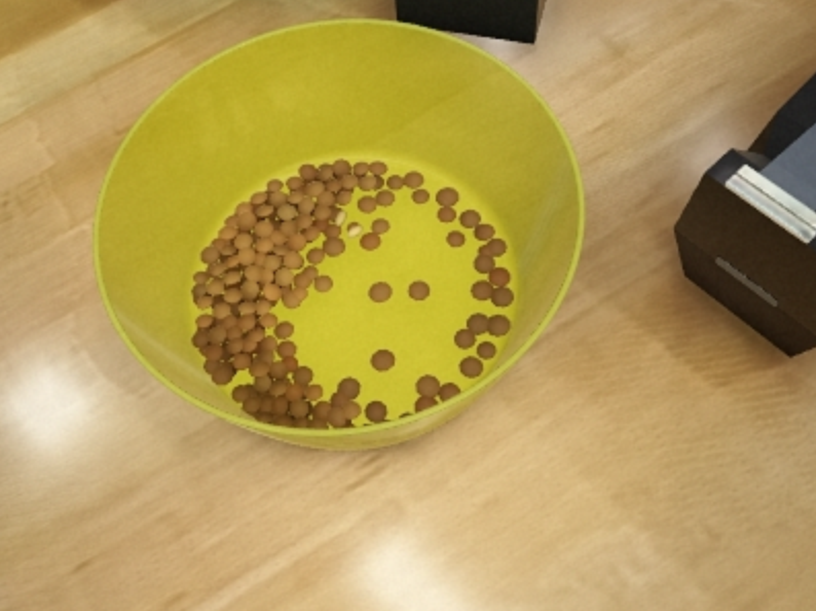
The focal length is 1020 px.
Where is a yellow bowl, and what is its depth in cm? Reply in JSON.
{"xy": [319, 108], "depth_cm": 29.8}
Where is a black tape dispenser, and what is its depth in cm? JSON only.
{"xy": [757, 249], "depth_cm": 23.2}
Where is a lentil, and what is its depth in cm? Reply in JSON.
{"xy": [327, 182], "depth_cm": 30.3}
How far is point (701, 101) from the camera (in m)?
0.311
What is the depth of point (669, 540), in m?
0.246
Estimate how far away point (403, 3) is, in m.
0.329
